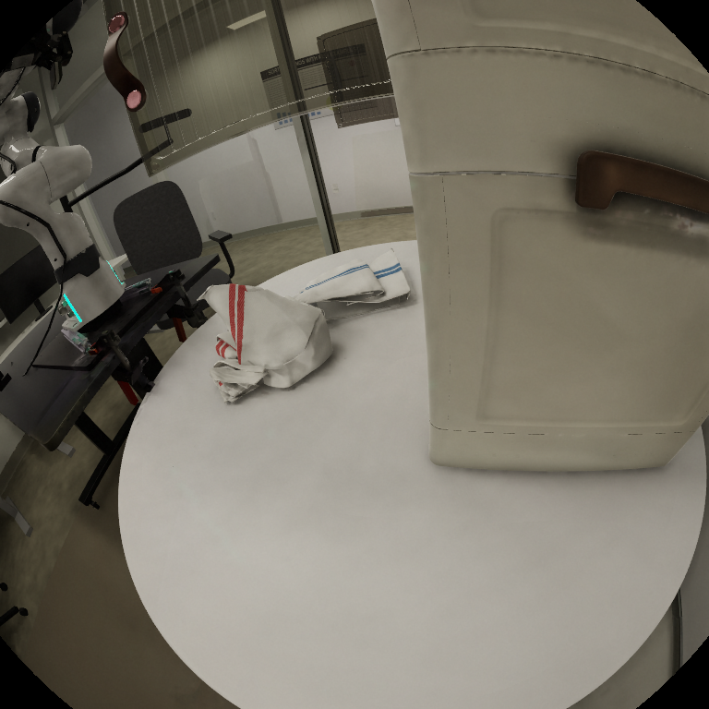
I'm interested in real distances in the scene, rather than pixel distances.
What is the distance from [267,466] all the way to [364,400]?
14.4 centimetres

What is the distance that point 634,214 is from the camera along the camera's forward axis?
0.334ft

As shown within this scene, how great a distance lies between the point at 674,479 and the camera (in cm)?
19.3

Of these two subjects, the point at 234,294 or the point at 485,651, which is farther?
the point at 234,294

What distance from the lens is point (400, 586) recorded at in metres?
0.21

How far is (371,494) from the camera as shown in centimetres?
29.0

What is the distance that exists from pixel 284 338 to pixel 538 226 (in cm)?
33.7

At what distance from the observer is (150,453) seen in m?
0.38

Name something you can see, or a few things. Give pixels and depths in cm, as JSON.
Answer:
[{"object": "stacked white cabinet", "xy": [573, 366], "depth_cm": 17.7}, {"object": "white towel", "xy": [297, 329], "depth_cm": 40.4}]

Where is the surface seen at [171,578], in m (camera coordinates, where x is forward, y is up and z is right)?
(0.233, -0.241, -0.197)

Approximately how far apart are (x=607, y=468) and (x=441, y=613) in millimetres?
218

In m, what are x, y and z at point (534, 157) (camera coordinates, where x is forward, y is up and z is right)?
(0.107, 0.091, 0.083)

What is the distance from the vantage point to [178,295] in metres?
0.60

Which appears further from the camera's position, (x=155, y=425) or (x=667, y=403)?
(x=155, y=425)

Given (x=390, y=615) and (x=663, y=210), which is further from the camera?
(x=390, y=615)

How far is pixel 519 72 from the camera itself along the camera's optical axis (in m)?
0.08

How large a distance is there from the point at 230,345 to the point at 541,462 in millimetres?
464

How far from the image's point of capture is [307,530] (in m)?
0.27
